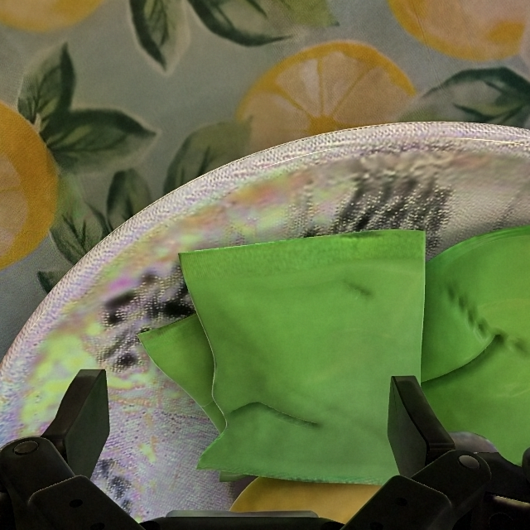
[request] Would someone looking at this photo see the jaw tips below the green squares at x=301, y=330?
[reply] Yes.
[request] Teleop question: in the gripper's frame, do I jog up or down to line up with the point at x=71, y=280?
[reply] Up.
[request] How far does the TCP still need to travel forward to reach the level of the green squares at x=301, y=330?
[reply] About 21 millimetres.
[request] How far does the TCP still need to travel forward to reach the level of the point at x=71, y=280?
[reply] About 12 millimetres.
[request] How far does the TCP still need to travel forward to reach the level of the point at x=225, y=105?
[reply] About 82 millimetres.
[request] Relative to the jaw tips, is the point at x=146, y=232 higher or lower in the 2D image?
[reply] Higher.
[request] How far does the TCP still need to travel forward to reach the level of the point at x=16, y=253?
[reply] About 82 millimetres.
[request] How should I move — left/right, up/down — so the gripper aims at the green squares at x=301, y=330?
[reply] 18 millimetres to the right and 11 millimetres up.
